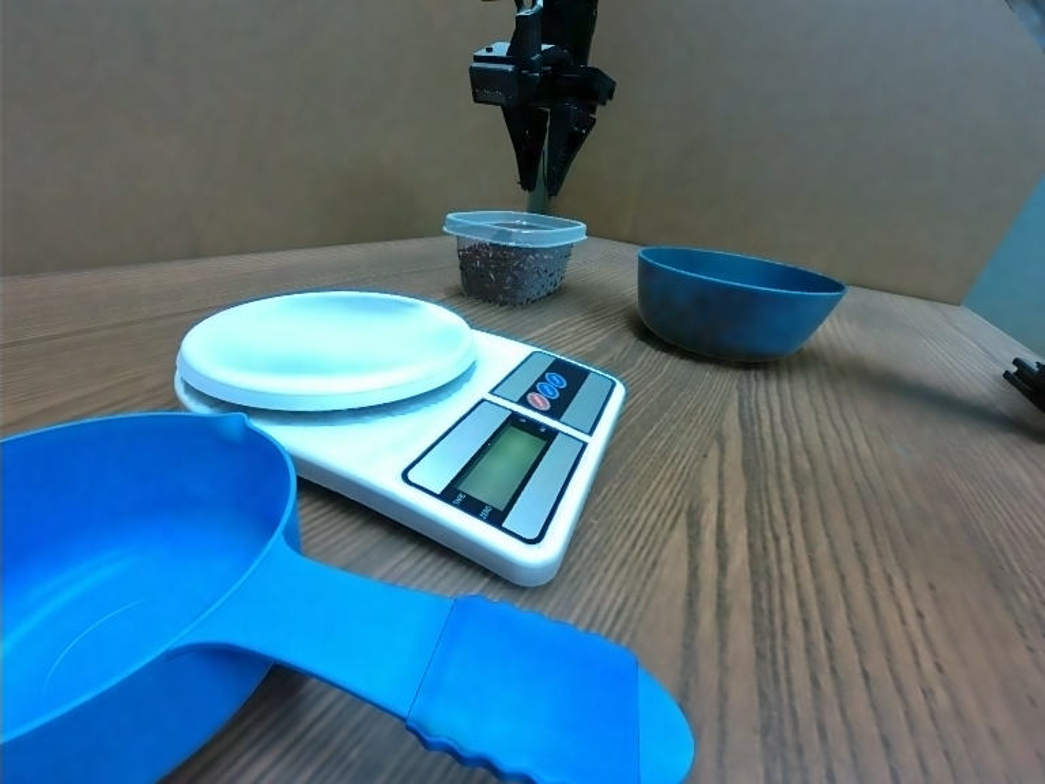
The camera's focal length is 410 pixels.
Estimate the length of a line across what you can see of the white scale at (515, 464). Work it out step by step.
Actual span ≈ 20.0 cm
Edges: (191, 329), (589, 490)
Apparent span = √((589 − 191)² + (490 − 329)²) = 429 px
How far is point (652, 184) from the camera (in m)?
0.843
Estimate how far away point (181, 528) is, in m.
0.134
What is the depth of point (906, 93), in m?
0.617
